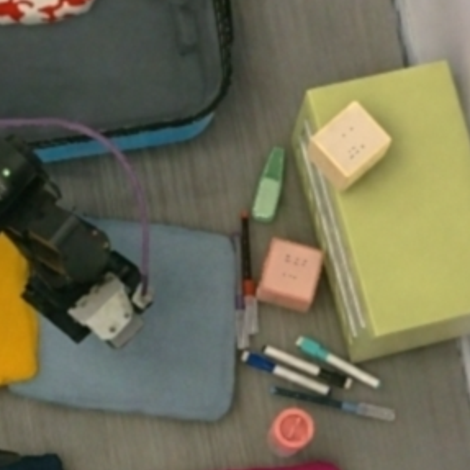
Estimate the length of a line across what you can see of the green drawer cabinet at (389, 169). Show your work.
Actual size ≈ 30.9 cm
Opposite edges: (364, 77), (436, 342)
Size in the image = √((436 − 364)² + (342 − 77)²) = 275 px
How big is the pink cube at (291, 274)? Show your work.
Actual size ≈ 6.3 cm
Opposite edges: (263, 267), (317, 282)
Size in the image = √((317 − 263)² + (282 − 267)²) = 56 px
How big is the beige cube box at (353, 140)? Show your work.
Actual size ≈ 8.0 cm
Opposite edges: (321, 171), (375, 121)
Size in the image = √((375 − 321)² + (171 − 121)²) = 74 px
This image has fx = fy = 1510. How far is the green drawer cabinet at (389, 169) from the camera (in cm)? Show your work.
Depth = focal length × actual size / size in the image = 1510 × 30.9 / 275 = 169.7 cm
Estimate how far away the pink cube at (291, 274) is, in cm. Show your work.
Depth = focal length × actual size / size in the image = 1510 × 6.3 / 56 = 169.9 cm
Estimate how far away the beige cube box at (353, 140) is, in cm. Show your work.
Depth = focal length × actual size / size in the image = 1510 × 8.0 / 74 = 163.2 cm
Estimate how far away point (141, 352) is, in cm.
171.9
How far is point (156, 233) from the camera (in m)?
1.750
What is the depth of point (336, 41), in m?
1.843
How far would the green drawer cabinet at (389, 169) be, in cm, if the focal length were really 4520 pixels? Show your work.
Depth = focal length × actual size / size in the image = 4520 × 30.9 / 275 = 507.9 cm
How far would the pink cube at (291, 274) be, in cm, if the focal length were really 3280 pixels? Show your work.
Depth = focal length × actual size / size in the image = 3280 × 6.3 / 56 = 369.0 cm
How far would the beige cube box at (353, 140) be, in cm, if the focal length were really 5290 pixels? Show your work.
Depth = focal length × actual size / size in the image = 5290 × 8.0 / 74 = 571.9 cm
